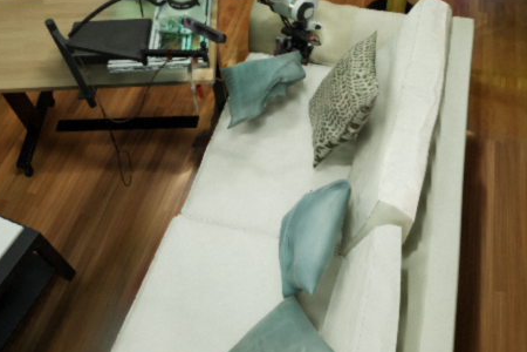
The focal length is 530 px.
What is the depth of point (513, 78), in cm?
307.2
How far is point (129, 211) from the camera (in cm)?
265.9
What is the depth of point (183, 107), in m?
3.060
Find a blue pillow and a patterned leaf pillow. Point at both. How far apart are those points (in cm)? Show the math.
Blue pillow: pixel (247, 90), depth ~ 219.8 cm
Patterned leaf pillow: pixel (350, 88), depth ~ 195.7 cm
Difference in the image plane ~ 39.8 cm
Depth difference = 219.8 - 195.7 = 24.1 cm
Straight-line distance = sqrt(difference in the image plane**2 + depth difference**2) = sqrt(39.8**2 + 24.1**2) = 46.5 cm
